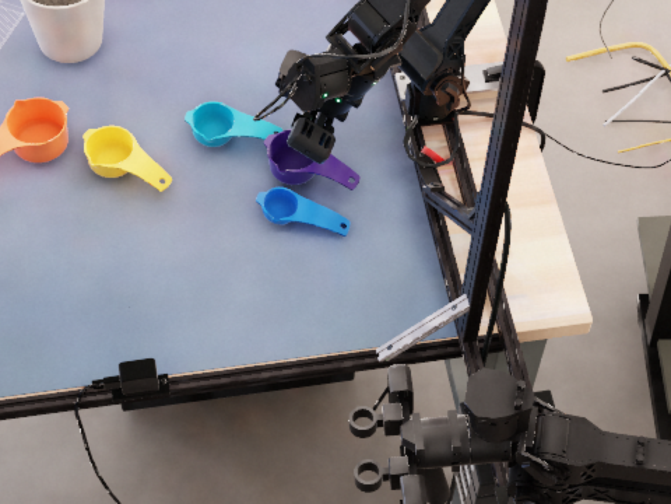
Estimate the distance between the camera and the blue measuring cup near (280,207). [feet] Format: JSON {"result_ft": 6.9}
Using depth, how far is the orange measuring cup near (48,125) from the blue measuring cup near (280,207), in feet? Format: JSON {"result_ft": 1.2}
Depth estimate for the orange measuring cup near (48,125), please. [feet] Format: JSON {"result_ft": 7.1}
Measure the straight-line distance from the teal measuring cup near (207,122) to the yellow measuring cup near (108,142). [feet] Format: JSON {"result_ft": 0.5}
